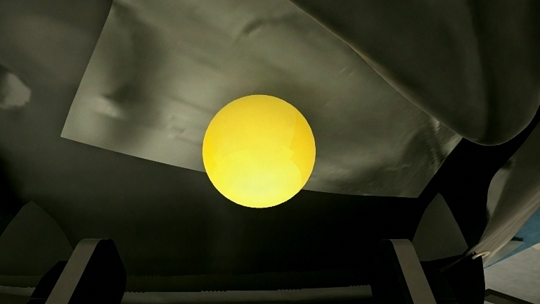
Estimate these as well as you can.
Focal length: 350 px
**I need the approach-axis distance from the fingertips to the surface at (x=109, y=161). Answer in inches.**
3.8 in more.

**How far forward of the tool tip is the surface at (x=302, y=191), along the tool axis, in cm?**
About 9.6 cm, forward only.

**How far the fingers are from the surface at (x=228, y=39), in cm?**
About 9.0 cm straight-line.

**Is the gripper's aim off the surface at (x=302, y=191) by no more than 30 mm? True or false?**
false

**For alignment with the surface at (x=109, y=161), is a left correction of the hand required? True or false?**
true

